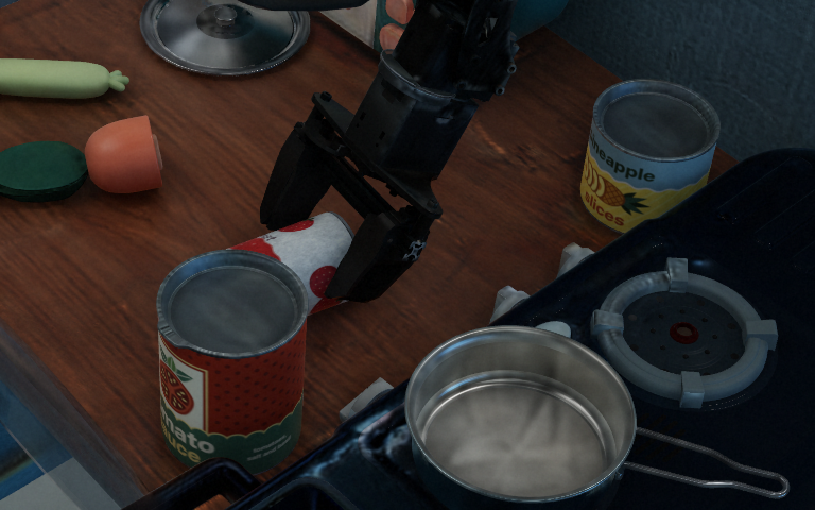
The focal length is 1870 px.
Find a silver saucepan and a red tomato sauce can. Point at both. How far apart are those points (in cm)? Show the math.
Silver saucepan: at (571, 403), depth: about 82.8 cm
Red tomato sauce can: at (226, 402), depth: about 81.5 cm
Offset in the image plane: about 15.1 cm
Depth offset = 82.8 - 81.5 = 1.3 cm
Distance = sqrt(offset in the image plane^2 + depth offset^2) = sqrt(15.1^2 + 1.3^2) = 15.2 cm
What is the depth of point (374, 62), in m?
1.08
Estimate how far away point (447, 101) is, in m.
0.87
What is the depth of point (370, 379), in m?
0.90
